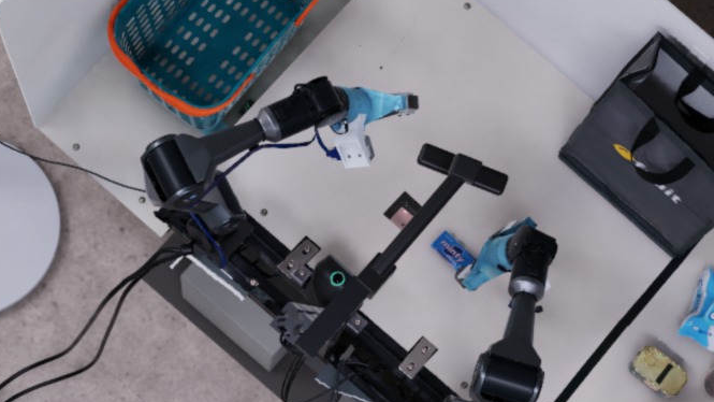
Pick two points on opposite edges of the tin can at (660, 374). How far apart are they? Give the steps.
Actual size ≈ 10.1 cm
Endpoints: (636, 354), (680, 390)
Size in pixels = √((680 - 636)² + (390 - 354)²) = 57 px
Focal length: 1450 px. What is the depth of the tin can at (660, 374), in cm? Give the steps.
Distance = focal length × actual size / size in pixels = 1450 × 10.1 / 57 = 256.9 cm
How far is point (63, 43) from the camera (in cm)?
256.7
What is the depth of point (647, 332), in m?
2.66
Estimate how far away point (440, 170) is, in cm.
192.3
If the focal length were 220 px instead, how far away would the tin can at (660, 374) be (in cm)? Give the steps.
Distance = focal length × actual size / size in pixels = 220 × 10.1 / 57 = 39.0 cm
